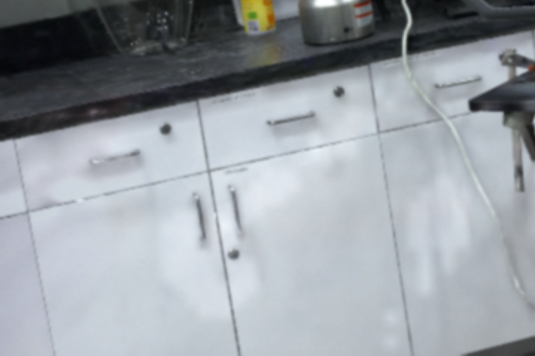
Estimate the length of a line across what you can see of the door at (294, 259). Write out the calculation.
Actual size ≈ 39.3 cm
Endpoints: (225, 270), (394, 244)
Apparent size = √((394 − 225)² + (270 − 244)²) = 171 px
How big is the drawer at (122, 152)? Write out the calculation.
Actual size ≈ 39.5 cm
Endpoints: (20, 174), (202, 136)
Apparent size = √((202 − 20)² + (174 − 136)²) = 186 px
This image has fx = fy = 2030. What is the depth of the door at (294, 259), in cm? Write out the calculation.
Distance = focal length × actual size / apparent size = 2030 × 39.3 / 171 = 466.5 cm
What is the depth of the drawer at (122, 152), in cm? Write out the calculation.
Distance = focal length × actual size / apparent size = 2030 × 39.5 / 186 = 431.1 cm
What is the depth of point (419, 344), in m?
4.607
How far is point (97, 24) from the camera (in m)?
4.835
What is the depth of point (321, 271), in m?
4.498
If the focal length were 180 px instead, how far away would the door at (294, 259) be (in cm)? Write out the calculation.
Distance = focal length × actual size / apparent size = 180 × 39.3 / 171 = 41.4 cm
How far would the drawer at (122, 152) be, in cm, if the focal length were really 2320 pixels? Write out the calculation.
Distance = focal length × actual size / apparent size = 2320 × 39.5 / 186 = 492.7 cm
